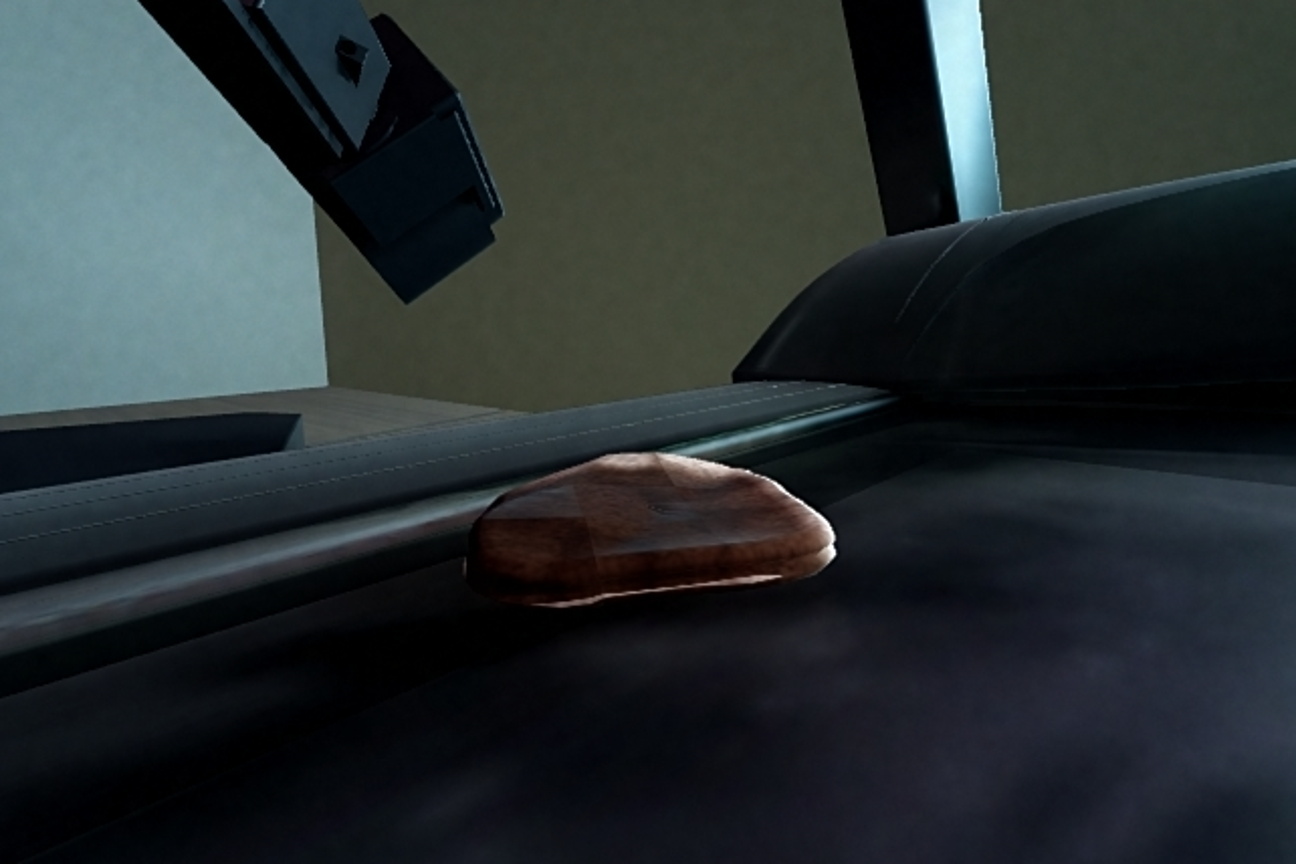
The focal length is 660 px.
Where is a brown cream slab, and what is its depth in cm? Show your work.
Location: (659, 529)
Edge pixels: (466, 546), (809, 507)
Size in the image = sqrt((809 - 466)^2 + (546 - 507)^2) = 345 px
Physical size: about 8.8 cm
Distance = focal length * physical size / size in the image = 660 * 8.8 / 345 = 16.8 cm
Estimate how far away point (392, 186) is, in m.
0.401
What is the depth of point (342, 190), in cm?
37.6
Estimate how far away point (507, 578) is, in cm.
14.8
